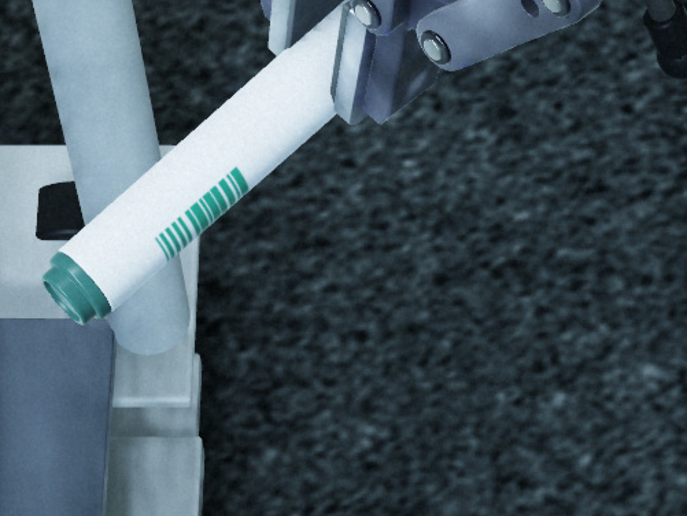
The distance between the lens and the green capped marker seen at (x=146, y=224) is 0.76 metres.
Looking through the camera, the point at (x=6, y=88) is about 1.75 metres away.
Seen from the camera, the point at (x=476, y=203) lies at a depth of 1.71 metres.
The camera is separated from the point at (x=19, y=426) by 1.61 metres.
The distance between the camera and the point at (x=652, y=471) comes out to 1.65 metres.
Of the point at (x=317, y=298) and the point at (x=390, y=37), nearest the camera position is the point at (x=390, y=37).
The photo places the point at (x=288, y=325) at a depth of 1.69 metres.
